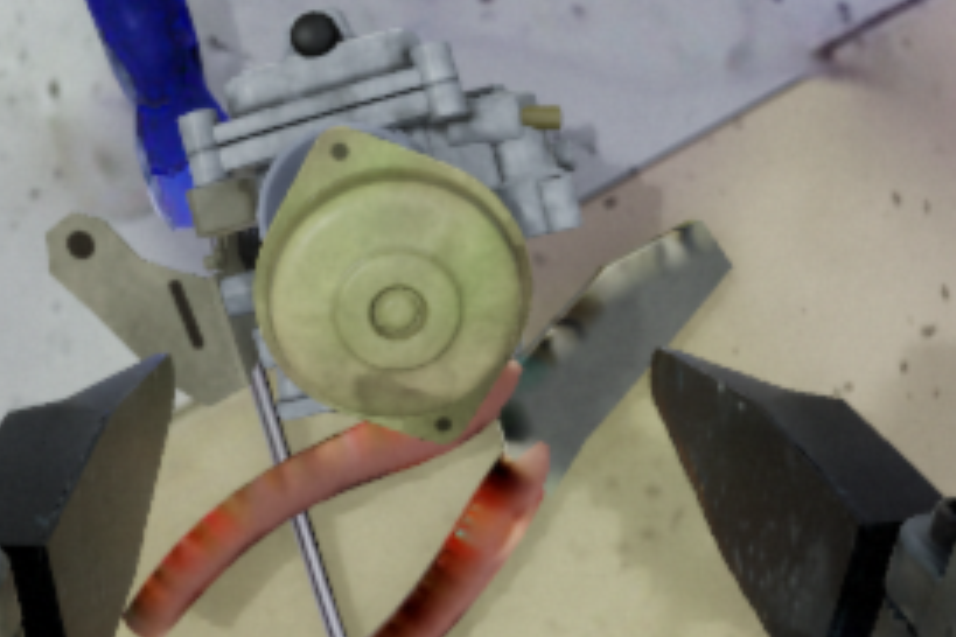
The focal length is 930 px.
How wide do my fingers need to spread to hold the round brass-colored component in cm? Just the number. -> 5
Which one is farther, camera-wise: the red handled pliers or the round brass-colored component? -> red handled pliers
